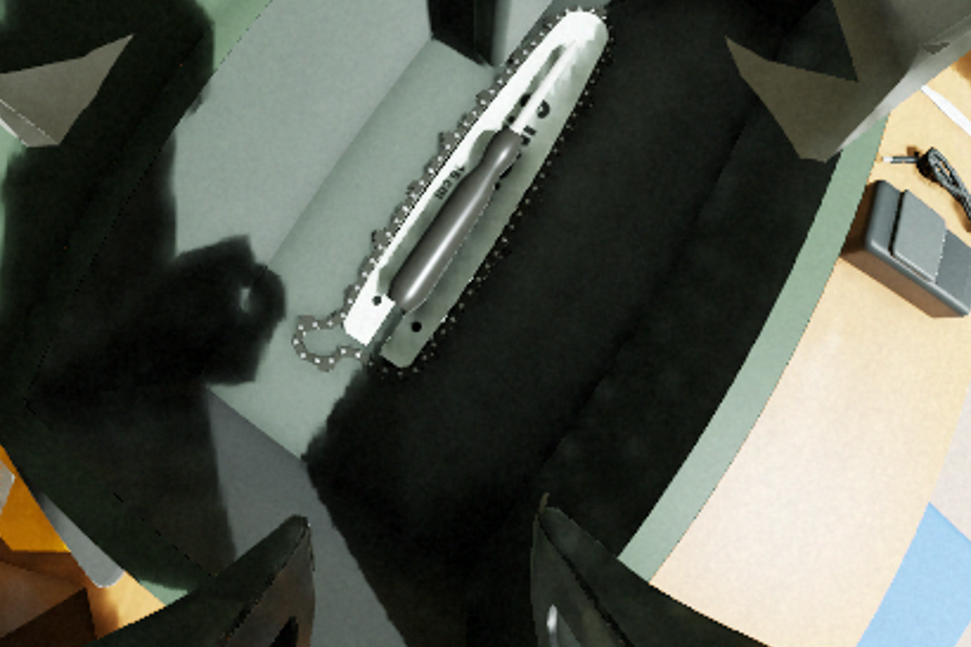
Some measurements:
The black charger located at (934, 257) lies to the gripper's right.
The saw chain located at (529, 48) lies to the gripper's right.
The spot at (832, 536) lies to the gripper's right.
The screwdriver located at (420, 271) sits 134 mm from the gripper's fingertips.
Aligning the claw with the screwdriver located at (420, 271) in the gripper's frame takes 3 mm left and 13 mm up.
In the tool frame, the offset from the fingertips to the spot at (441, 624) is 5 mm right, 84 mm down and 47 mm forward.
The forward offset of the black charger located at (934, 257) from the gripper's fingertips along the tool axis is 112 mm.
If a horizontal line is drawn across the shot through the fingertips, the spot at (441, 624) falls below it.
